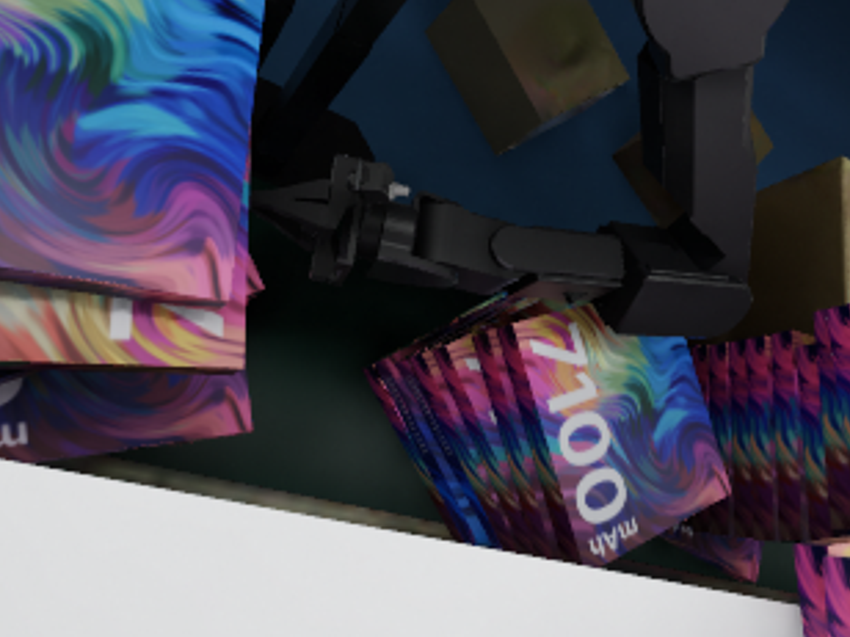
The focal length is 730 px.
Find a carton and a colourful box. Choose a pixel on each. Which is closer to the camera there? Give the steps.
Carton: at (547, 45), depth ≈ 199.4 cm
Colourful box: at (633, 461), depth ≈ 86.3 cm
Comparison: 86.3 < 199.4
Closer to the camera: colourful box
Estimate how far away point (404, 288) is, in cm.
103.4
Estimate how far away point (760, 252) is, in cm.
156.4
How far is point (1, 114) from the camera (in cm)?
45.6
